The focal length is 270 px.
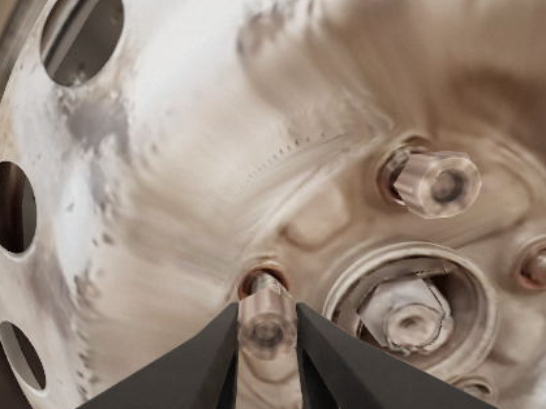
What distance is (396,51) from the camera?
7.3 centimetres

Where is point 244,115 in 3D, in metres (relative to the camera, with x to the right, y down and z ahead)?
(-0.008, -0.023, 0.071)

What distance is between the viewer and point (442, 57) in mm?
78

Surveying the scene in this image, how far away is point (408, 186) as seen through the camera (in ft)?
0.285

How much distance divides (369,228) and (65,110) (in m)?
0.111

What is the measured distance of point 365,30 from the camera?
66 millimetres

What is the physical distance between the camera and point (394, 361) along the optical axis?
0.049 meters

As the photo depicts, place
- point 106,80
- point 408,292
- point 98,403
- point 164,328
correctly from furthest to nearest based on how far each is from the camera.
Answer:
point 408,292, point 164,328, point 106,80, point 98,403

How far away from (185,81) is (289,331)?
0.077 metres

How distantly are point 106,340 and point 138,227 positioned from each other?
39 mm

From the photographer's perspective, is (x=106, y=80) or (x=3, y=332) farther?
(x=3, y=332)

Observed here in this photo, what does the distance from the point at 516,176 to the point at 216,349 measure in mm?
126

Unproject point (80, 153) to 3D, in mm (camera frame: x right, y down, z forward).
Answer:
(-53, -14, 71)

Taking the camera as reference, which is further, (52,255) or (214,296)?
(214,296)

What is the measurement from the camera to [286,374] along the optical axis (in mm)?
129

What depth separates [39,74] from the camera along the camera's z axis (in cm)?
7.6

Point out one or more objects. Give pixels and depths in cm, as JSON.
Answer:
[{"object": "lug nut", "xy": [269, 343], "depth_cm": 9.0}]

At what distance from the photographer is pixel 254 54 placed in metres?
0.063
